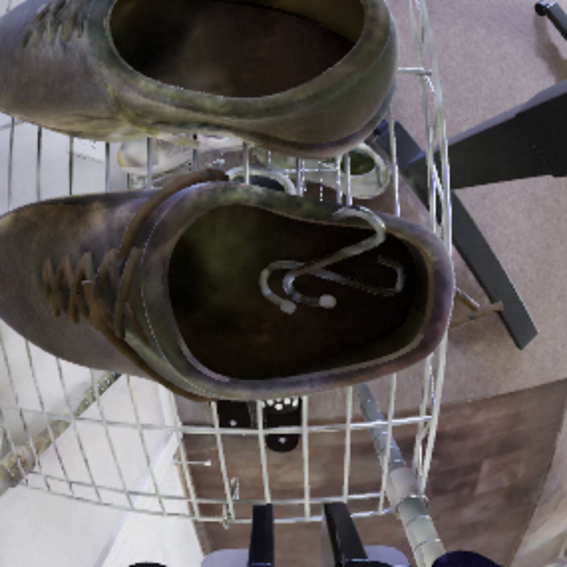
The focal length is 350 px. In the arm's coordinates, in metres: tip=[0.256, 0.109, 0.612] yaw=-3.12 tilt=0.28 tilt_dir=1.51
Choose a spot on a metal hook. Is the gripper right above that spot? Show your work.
Metal hook: at (289, 289)
Going straight down, the gripper lands at: (290, 275)
Error right in the picture ≈ -0.005 m
Error up in the picture ≈ 0.068 m (measured in the arm's xy plane; from this camera angle, the point appears below the landing spot)
Picture right, in the arm's axes = (cos(yaw), sin(yaw)) = (cos(-3.12), sin(-3.12)) = (-1.000, -0.022)
Picture up, in the arm's axes = (-sin(yaw), cos(yaw)) = (0.022, -1.000)
Move = error right × picture right + error up × picture up = -0.005 × (-1.000, -0.022) + 0.068 × (0.022, -1.000) = (0.006, -0.068) m
Goal = tip + move = (0.256, 0.109) + (0.006, -0.068) = (0.262, 0.041) m
Length of the move = √(0.006² + (-0.068)²) = 0.068 m
Lined up (within 0.02 m)? 0.068 ≥ 0.02, so no
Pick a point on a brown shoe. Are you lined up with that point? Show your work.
Brown shoe: at (211, 329)
Going straight down, the gripper lands at: (290, 275)
Error right in the picture ≈ -0.044 m
Error up in the picture ≈ 0.046 m (measured in the arm's xy plane; from this camera angle, the point appears below the landing spot)
Picture right, in the arm's axes = (cos(yaw), sin(yaw)) = (cos(-3.12), sin(-3.12)) = (-1.000, -0.022)
Picture up, in the arm's axes = (-sin(yaw), cos(yaw)) = (0.022, -1.000)
Move = error right × picture right + error up × picture up = -0.044 × (-1.000, -0.022) + 0.046 × (0.022, -1.000) = (0.045, -0.045) m
Goal = tip + move = (0.256, 0.109) + (0.045, -0.045) = (0.301, 0.064) m
Length of the move = √(0.045² + (-0.045)²) = 0.064 m
Lined up (within 0.02 m)? 0.064 ≥ 0.02, so no
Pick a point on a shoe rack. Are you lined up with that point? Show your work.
Shoe rack: at (402, 490)
Going straight down, the gripper lands at: (290, 275)
Error right in the picture ≈ 0.089 m
Error up in the picture ≈ -0.105 m
Picture right, in the arm's axes = (cos(yaw), sin(yaw)) = (cos(-3.12), sin(-3.12)) = (-1.000, -0.022)
Picture up, in the arm's axes = (-sin(yaw), cos(yaw)) = (0.022, -1.000)
Move = error right × picture right + error up × picture up = 0.089 × (-1.000, -0.022) + (-0.105) × (0.022, -1.000) = (-0.091, 0.103) m
Goal = tip + move = (0.256, 0.109) + (-0.091, 0.103) = (0.165, 0.212) m
Length of the move = √((-0.091)² + 0.103²) = 0.137 m
Lined up (within 0.02 m)? 0.137 ≥ 0.02, so no
